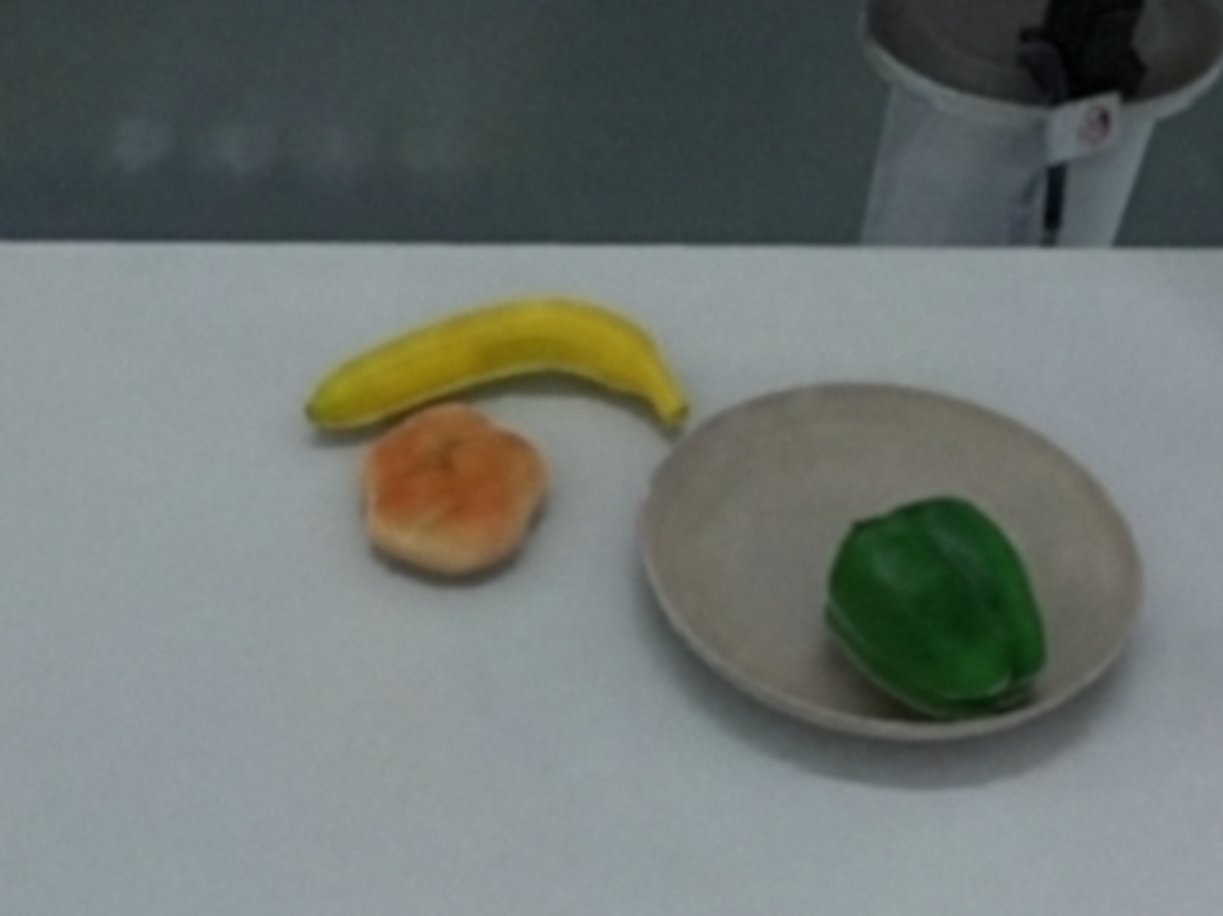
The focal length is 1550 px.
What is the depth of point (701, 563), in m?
0.72
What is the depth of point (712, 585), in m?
0.71
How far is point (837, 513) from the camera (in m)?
0.74
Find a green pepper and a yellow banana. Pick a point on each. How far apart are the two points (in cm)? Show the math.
Green pepper: at (922, 637), depth ≈ 61.8 cm
Yellow banana: at (413, 363), depth ≈ 78.7 cm
Gap in the image plane ≈ 24.7 cm
Depth gap = 78.7 - 61.8 = 16.9 cm
Total distance = √(gap in the image plane² + depth gap²) = √(24.7² + 16.9²) = 29.9 cm
